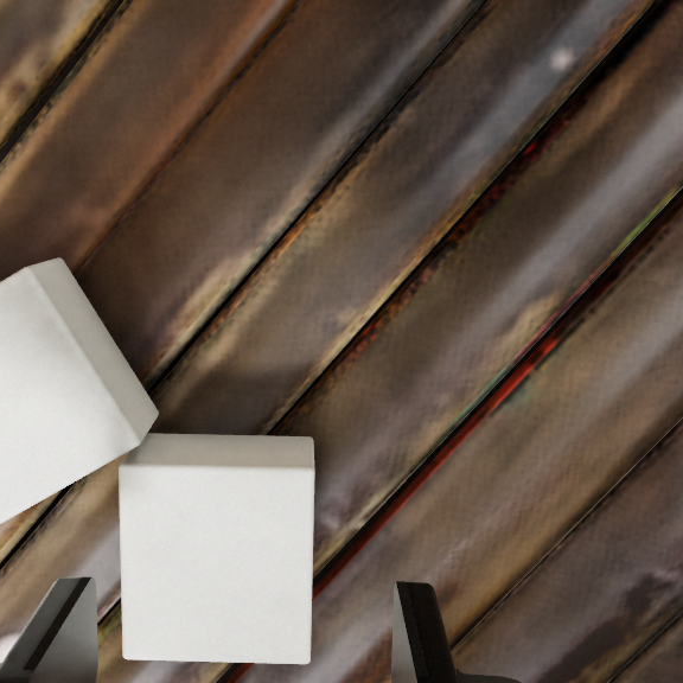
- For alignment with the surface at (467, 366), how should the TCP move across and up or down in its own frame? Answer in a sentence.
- Move the gripper 2.0 inches to the right and 1.6 inches up.
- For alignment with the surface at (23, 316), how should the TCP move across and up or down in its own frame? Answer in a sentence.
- Move the gripper 2.0 inches to the left and 2.2 inches up.
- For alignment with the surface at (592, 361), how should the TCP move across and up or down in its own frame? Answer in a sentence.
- Move the gripper 3.2 inches to the right and 1.6 inches up.
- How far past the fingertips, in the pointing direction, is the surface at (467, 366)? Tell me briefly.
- Approximately 2.2 inches.
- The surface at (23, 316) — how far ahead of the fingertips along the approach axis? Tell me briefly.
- 1.0 inches in the pointing direction.
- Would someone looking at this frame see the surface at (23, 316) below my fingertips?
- No.
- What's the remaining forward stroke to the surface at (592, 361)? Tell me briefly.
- 2.2 inches more.
